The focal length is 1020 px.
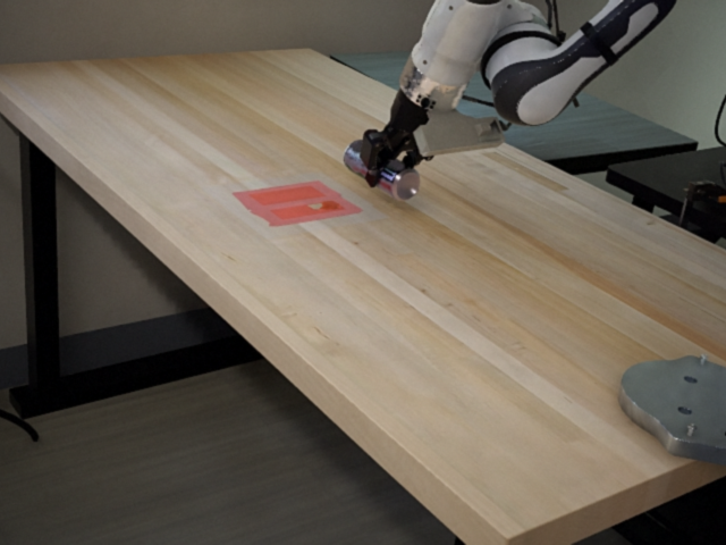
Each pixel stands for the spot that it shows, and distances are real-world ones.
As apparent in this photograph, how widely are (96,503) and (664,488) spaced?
50.37 inches

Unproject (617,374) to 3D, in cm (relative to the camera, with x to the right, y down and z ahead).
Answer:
(28.9, 11.5, 115.9)

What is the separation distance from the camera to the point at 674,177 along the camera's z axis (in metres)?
1.73

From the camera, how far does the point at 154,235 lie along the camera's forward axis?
138.6 cm

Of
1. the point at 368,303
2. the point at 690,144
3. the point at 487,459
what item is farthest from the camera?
the point at 690,144

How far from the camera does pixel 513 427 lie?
3.405ft

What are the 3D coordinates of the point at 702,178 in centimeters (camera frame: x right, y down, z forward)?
(58.1, -16.0, 174.5)

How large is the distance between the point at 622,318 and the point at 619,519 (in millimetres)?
362

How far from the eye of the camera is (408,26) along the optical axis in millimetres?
2500

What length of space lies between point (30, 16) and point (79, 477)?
0.91 m

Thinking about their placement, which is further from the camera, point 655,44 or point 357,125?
point 655,44

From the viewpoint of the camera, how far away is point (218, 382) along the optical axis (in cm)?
240.1

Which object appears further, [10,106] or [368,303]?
[10,106]

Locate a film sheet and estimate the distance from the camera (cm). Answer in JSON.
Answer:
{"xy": [271, 208], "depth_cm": 148.0}

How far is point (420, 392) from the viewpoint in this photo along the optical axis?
107.8 centimetres

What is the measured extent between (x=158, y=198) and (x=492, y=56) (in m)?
0.52

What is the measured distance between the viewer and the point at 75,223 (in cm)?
221.5

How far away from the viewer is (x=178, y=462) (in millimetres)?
2112
